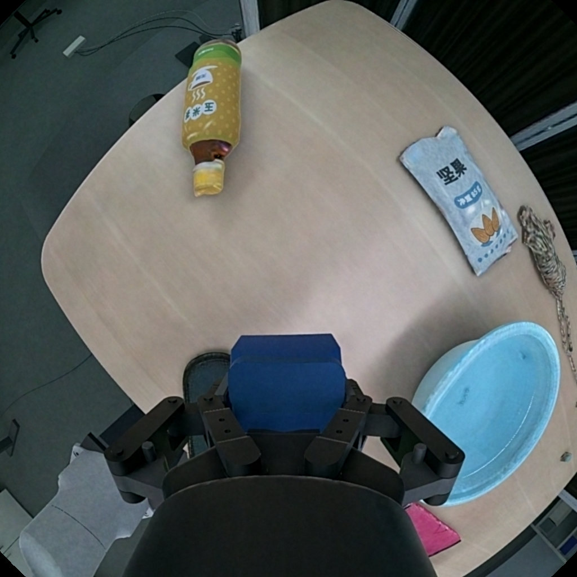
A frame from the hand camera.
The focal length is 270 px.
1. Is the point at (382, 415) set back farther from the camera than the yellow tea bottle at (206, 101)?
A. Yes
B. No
B
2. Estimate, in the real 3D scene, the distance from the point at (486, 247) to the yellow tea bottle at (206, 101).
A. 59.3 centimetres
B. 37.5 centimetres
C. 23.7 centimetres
B
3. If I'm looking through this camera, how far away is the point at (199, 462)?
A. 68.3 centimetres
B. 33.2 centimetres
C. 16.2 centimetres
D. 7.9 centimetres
D
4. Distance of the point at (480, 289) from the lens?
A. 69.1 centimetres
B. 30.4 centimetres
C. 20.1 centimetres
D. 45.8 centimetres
B
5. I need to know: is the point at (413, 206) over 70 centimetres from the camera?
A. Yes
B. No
B
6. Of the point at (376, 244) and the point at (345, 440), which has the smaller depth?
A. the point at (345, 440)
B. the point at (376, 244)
A
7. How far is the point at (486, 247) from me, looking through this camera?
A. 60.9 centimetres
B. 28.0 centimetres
B
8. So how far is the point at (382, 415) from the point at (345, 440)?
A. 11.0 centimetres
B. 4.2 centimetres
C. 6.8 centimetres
B
